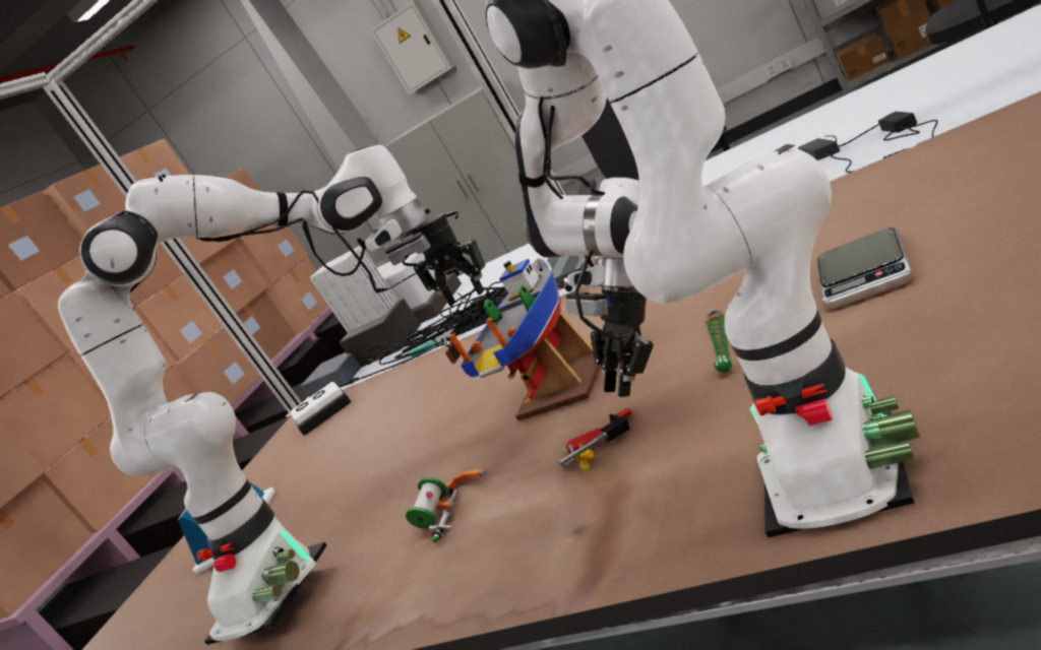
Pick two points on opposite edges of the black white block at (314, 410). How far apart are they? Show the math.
Actual size ~ 16.5 cm
Edges: (295, 424), (342, 391)
Apparent size = sqrt((342 - 295)**2 + (424 - 391)**2) = 57 px
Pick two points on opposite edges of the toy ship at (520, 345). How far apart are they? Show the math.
Actual size ~ 24.7 cm
Edges: (499, 304), (554, 409)
Apparent size = sqrt((554 - 499)**2 + (409 - 304)**2) = 119 px
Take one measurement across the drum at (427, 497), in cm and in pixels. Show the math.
Actual size ~ 9.2 cm
Edges: (417, 526), (435, 478)
Apparent size = sqrt((435 - 417)**2 + (526 - 478)**2) = 51 px
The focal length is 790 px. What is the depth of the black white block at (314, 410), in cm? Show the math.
Distance = focal length * actual size / apparent size = 790 * 16.5 / 57 = 228.7 cm
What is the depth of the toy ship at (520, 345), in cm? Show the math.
Distance = focal length * actual size / apparent size = 790 * 24.7 / 119 = 164.0 cm
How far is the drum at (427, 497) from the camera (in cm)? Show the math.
Distance = focal length * actual size / apparent size = 790 * 9.2 / 51 = 142.5 cm
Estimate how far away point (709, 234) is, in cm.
88.6
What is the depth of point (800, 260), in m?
0.91
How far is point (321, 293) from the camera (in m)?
2.65
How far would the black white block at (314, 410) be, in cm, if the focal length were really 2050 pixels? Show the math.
Distance = focal length * actual size / apparent size = 2050 * 16.5 / 57 = 593.4 cm
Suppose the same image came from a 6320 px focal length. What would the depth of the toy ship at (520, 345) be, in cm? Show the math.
Distance = focal length * actual size / apparent size = 6320 * 24.7 / 119 = 1311.8 cm
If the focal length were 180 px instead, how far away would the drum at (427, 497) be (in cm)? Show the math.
Distance = focal length * actual size / apparent size = 180 * 9.2 / 51 = 32.5 cm
